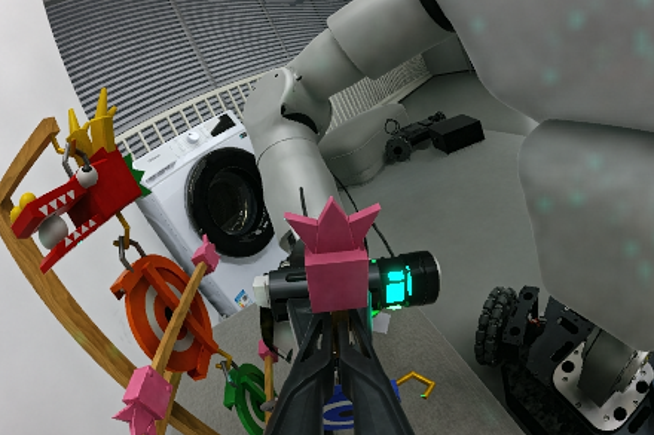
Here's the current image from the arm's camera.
Q: Give the straight-line distance between the stand at pixel (49, 296) and the tool tip. No need to be exact. Say it as you would aloud.
A: eighteen centimetres
